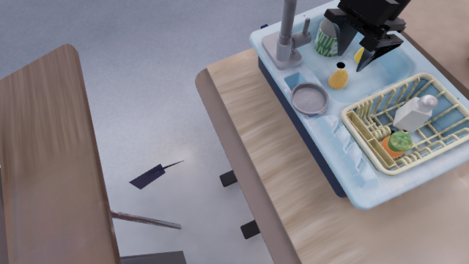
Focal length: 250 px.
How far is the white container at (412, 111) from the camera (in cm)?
42.0
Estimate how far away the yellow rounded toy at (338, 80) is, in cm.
50.0
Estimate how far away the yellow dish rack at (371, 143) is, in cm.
41.5
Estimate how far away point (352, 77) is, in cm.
52.0
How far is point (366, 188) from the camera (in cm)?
37.3
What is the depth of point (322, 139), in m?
0.41
